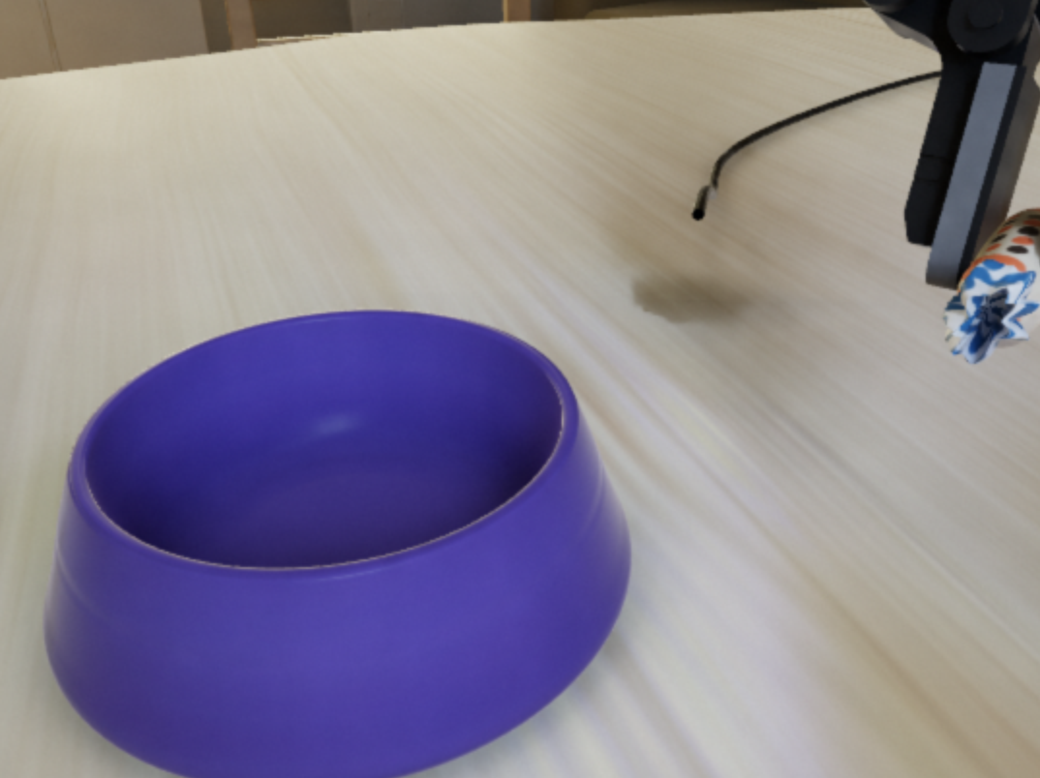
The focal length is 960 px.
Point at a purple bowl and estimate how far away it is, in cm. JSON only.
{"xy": [450, 519], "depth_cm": 21.4}
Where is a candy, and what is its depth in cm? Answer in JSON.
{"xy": [978, 322], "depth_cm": 15.0}
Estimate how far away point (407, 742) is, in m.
0.15
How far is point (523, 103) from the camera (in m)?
0.57
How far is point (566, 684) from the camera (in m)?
0.17
